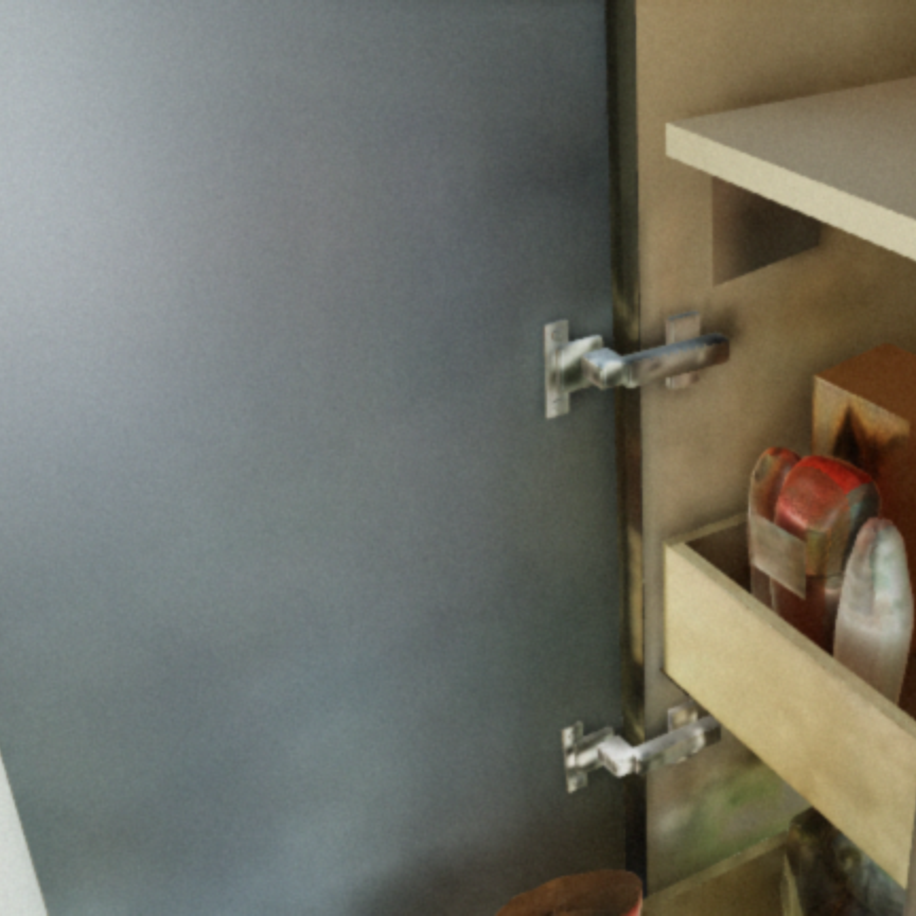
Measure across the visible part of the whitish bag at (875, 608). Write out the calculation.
Physical size ≈ 4.4 cm
Edges: (839, 602), (913, 616)
Size in the image = √((913 - 839)² + (616 - 602)²) = 75 px
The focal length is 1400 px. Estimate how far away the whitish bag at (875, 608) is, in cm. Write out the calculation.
Depth = focal length · physical size / size in the image = 1400 · 4.4 / 75 = 82.1 cm
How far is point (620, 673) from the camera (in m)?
0.988
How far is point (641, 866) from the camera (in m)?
1.071
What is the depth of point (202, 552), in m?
0.780
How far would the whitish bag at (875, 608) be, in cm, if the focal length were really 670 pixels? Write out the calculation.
Depth = focal length · physical size / size in the image = 670 · 4.4 / 75 = 39.3 cm
